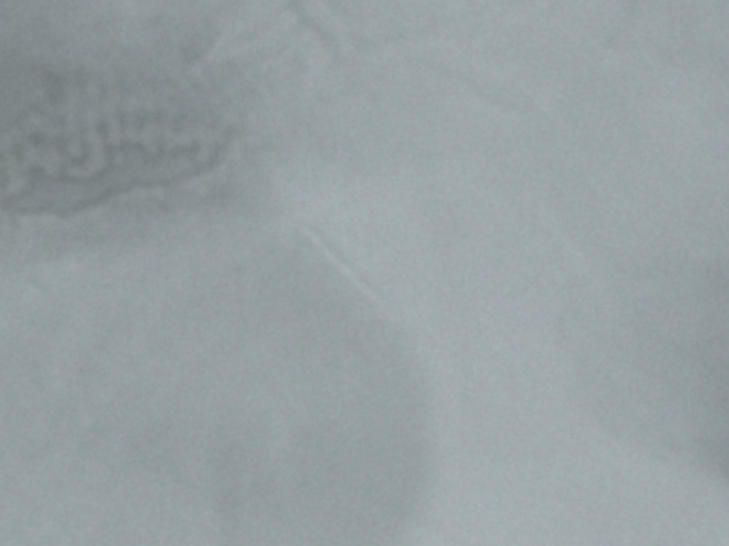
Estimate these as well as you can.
Estimate the distance between the camera and point (620, 224). In inches, please. No need to be exact. Don't use digits.
five inches
Find the depth of point (242, 142). In inches, please. No need to be exact. Don't use digits.
five inches
Tell me if point (27, 243) is nearer to the camera than 8 inches. Return a boolean.
true
Could you estimate how far point (245, 16) is from the camera (inches)? No need to be exact. Don't use digits.
five inches
How far is point (185, 496) from where the picture was taken (inches)? No need to be exact. Don't use digits.
six inches
Camera distance of point (394, 471) (inches)? No need to be exact. Don't use digits.
six inches
How much distance separates the camera from point (720, 215) (inches)? No need to be exact. Don't use digits.
five inches
